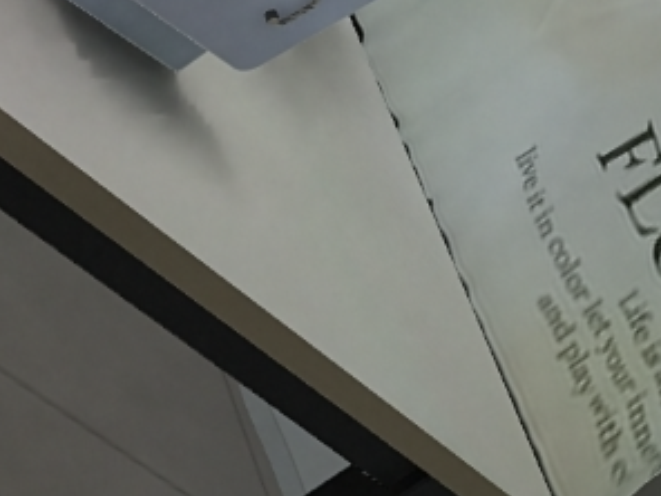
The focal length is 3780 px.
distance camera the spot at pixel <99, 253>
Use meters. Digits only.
1.88
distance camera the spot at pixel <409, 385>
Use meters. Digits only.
2.02
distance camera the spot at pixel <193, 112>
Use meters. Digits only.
1.97
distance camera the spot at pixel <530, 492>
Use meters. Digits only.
2.09
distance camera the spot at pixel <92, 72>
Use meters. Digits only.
1.87
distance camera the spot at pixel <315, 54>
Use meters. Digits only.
2.25
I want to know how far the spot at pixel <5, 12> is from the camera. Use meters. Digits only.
1.81
